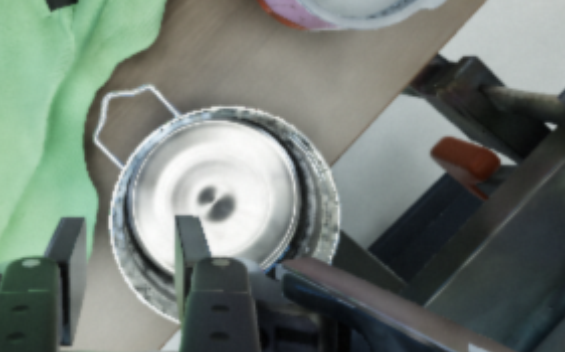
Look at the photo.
<question>Is distance camera to the point at column 177, row 224 smaller than 4 inches?
a: Yes b: No</question>
<answer>b</answer>
<question>distance from camera to the point at column 31, row 216?
a: 9.2 inches b: 4.4 inches c: 19.3 inches d: 40.5 inches</question>
<answer>a</answer>
<question>I want to know how far the point at column 503, row 232 is from the camera.
a: 6.6 inches b: 15.5 inches c: 10.1 inches d: 23.8 inches</question>
<answer>c</answer>
<question>Of the point at column 387, row 5 and the point at column 334, row 61, which has the smaller depth?
a: the point at column 387, row 5 b: the point at column 334, row 61</question>
<answer>a</answer>
<question>Depth to the point at column 37, row 316, please.
a: 1.9 inches b: 3.3 inches</question>
<answer>b</answer>
<question>Does the gap between the lens and the point at column 563, row 125 exceed 17 inches?
a: Yes b: No</question>
<answer>b</answer>
<question>How far from the point at column 177, row 224 is the point at column 503, row 232?
a: 47.5 inches b: 24.0 inches c: 6.1 inches d: 12.1 inches</question>
<answer>c</answer>
